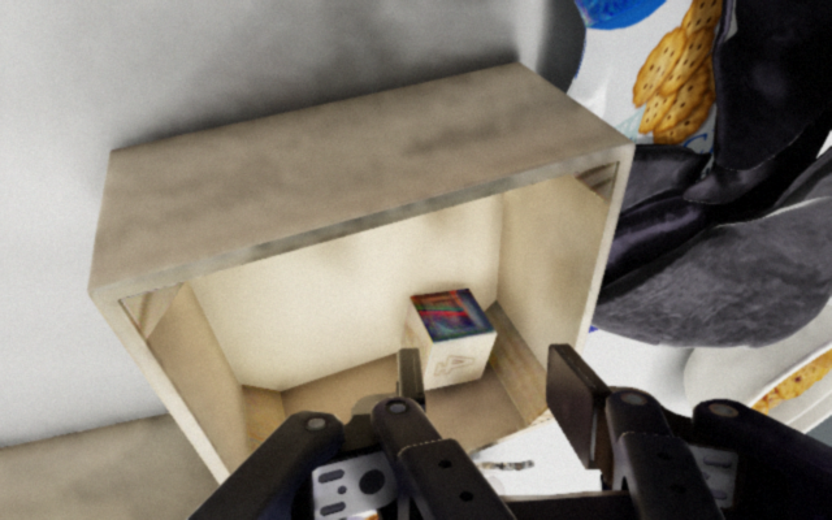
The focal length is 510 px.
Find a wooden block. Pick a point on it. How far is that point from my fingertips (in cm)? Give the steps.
Where the fingertips would meet: pixel (481, 370), depth ≈ 16.8 cm
Wooden block: pixel (446, 323), depth ≈ 21.1 cm
Forward = object depth - fingertip depth = 21.1 - 16.8 = 4.3 cm
Right of the fingertips ≈ -0.9 cm
Down from the fingertips ≈ -1.0 cm
Total distance = sqrt(forward^2 + right^2 + down^2) = sqrt(4.3^2 + (-0.9)^2 + (-1.0)^2) = 4.5 cm
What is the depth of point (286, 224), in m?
0.114
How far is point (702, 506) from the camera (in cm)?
8.0
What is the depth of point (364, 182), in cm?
12.4
